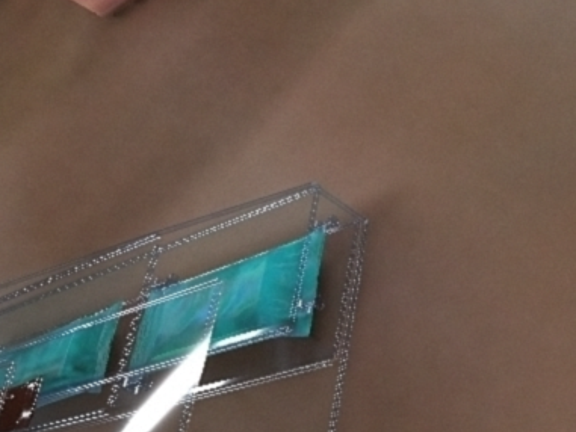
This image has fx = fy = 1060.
nearer the camera, point x=2, y=163 or point x=549, y=30 - point x=549, y=30
point x=86, y=237 depth value - 0.679m
range to point x=56, y=29 - 0.959m
point x=307, y=133 distance from lens - 0.563m
point x=331, y=169 observed depth - 0.529m
point x=294, y=5 camera range - 0.655m
